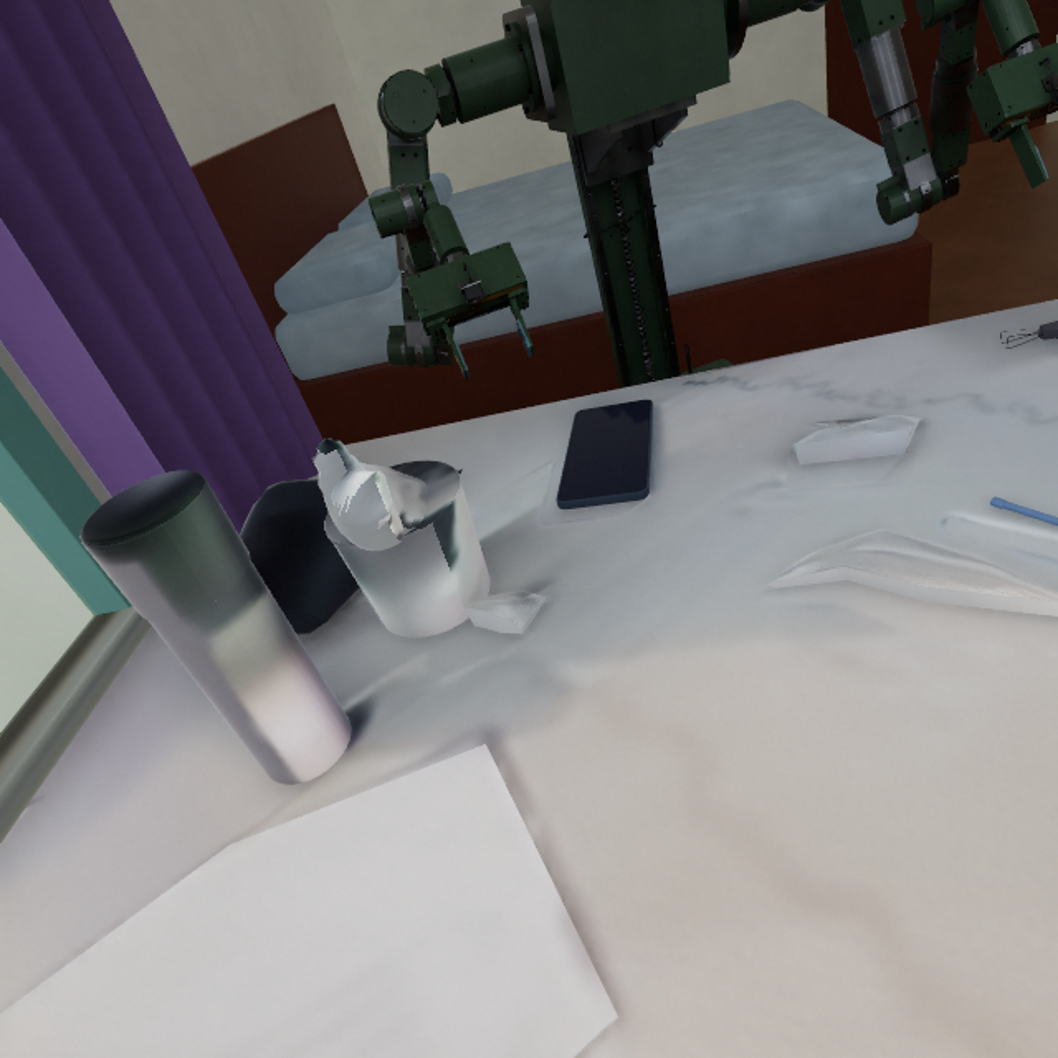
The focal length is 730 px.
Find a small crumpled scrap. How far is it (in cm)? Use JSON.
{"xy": [509, 607], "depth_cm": 53.3}
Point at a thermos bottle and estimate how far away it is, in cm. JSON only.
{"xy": [195, 562], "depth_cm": 37.5}
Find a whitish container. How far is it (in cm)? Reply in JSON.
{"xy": [377, 528], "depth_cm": 43.5}
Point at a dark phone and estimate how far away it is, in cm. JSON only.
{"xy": [614, 471], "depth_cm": 65.2}
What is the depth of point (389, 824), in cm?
42.7
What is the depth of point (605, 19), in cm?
109.5
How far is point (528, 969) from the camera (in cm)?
34.2
